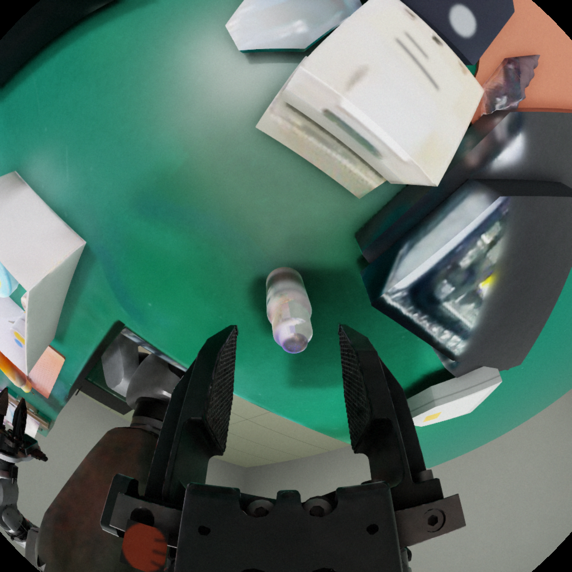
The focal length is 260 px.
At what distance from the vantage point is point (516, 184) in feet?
0.27

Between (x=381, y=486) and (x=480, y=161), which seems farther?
(x=480, y=161)

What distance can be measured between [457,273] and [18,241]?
231 mm

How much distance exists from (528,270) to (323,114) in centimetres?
12.7

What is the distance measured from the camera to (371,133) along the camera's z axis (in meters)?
0.07

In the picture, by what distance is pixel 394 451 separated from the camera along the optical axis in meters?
0.05

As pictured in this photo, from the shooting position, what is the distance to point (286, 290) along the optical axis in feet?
0.40

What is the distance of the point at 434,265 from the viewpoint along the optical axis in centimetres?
9.5

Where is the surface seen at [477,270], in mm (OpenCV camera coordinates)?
(87, -7, 95)

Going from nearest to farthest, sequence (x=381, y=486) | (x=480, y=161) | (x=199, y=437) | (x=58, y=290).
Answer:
(x=381, y=486) → (x=199, y=437) → (x=480, y=161) → (x=58, y=290)

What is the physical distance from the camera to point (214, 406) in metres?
0.07

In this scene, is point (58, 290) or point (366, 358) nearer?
point (366, 358)

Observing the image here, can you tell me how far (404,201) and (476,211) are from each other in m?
0.04

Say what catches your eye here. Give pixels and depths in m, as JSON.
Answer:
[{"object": "cream box", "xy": [403, 79], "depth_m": 0.057}, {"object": "bottle", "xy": [289, 321], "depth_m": 0.105}]

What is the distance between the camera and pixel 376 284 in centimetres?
11.1

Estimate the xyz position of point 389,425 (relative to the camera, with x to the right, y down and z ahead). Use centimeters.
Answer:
(2.8, 3.8, 6.0)

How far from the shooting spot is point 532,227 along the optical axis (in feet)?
0.26

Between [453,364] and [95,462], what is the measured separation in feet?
1.33
